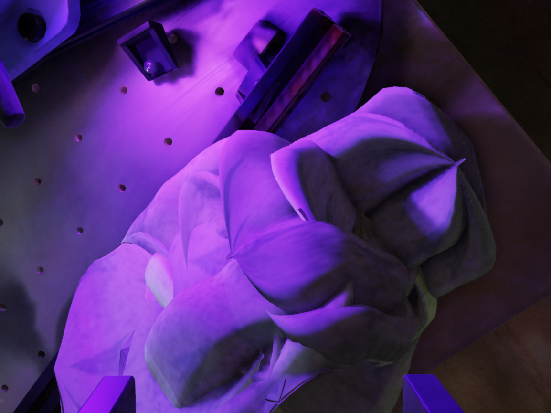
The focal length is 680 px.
Query: Compared with the spot at (457, 278), is the spot at (468, 50) closer to the camera? Write 1 for yes and 0 for no.
Result: 0
Query: Compared with the spot at (508, 301), is the spot at (525, 69) closer to the camera? Write 1 for yes and 0 for no.
Result: 0
Query: Compared with the spot at (364, 153), is the spot at (509, 56) closer to the camera? Write 1 for yes and 0 for no.
Result: 0
Query: Is the spot at (495, 90) more than 46 centimetres from where the picture was taken? Write 1 for yes and 0 for no.
Result: 1
Query: Give the 3D distance separating the spot at (508, 301) and the spot at (495, 90). Give it in centimeters. Leave out the unit.
Result: 74.5
